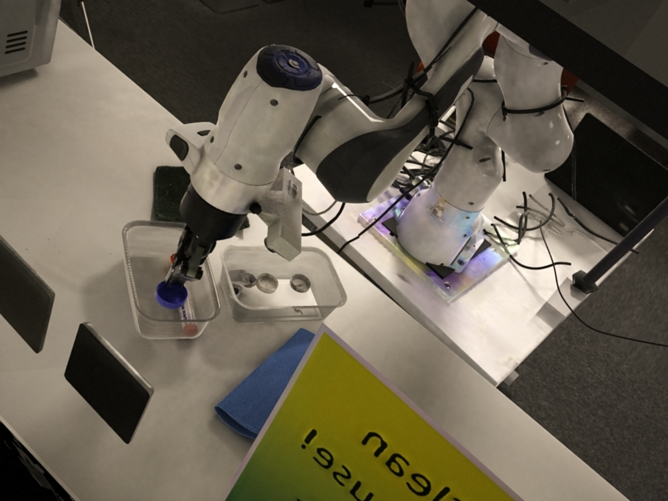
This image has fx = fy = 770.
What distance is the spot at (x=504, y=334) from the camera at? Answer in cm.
149.6 centimetres

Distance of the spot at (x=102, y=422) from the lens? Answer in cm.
87.1 centimetres

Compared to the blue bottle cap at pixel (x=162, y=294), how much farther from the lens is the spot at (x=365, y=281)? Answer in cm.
24.2 centimetres

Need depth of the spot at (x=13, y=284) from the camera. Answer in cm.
68.8 centimetres

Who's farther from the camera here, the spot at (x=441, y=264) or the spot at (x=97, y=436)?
the spot at (x=441, y=264)

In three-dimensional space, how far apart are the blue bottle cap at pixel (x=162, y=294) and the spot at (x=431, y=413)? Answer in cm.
40.4 centimetres

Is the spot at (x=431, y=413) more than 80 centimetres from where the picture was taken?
yes

